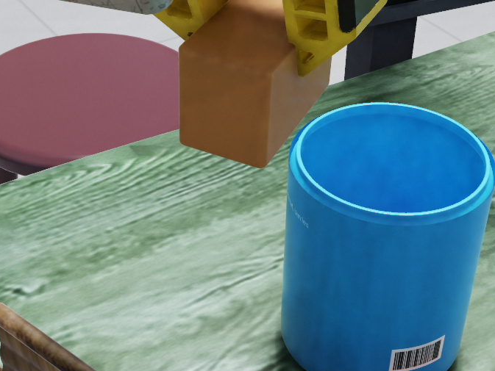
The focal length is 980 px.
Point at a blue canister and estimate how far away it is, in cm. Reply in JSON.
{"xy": [390, 268], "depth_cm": 43.1}
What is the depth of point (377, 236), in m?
0.421
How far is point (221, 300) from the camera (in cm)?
53.6
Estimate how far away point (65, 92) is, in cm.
125.4
